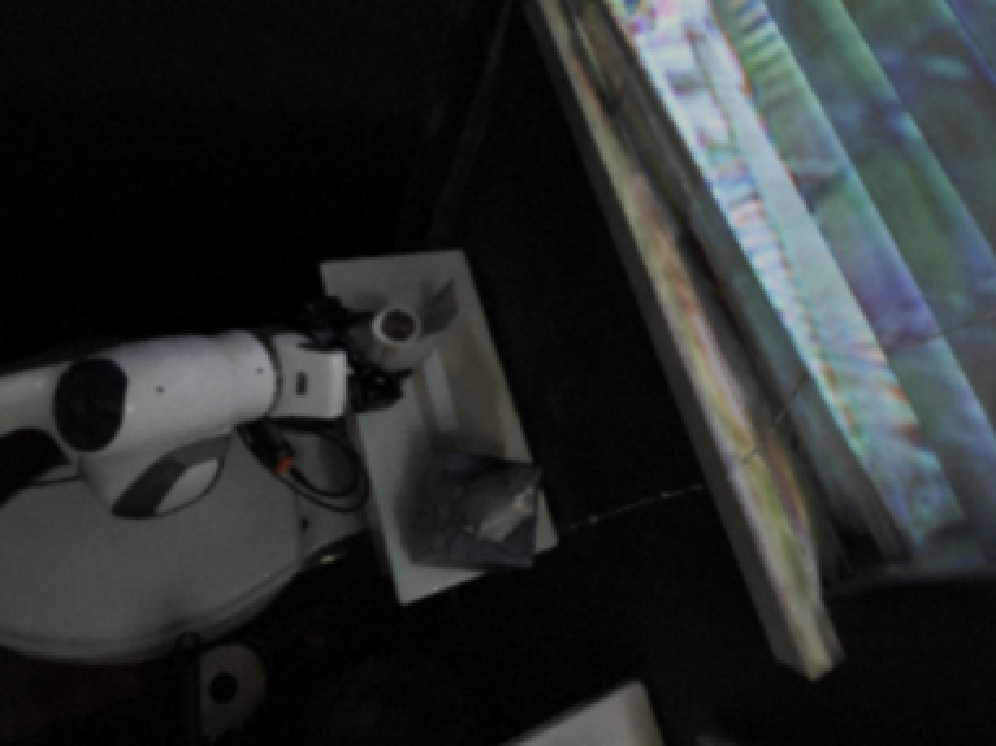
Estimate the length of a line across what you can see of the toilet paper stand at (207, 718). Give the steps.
Actual size ~ 15.8 cm
Endpoints: (153, 695), (246, 734)
Size in the image = sqrt((246 - 153)**2 + (734 - 695)**2) = 101 px
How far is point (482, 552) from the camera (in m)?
0.586
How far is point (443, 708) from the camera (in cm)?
110.5
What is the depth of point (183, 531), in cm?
90.5
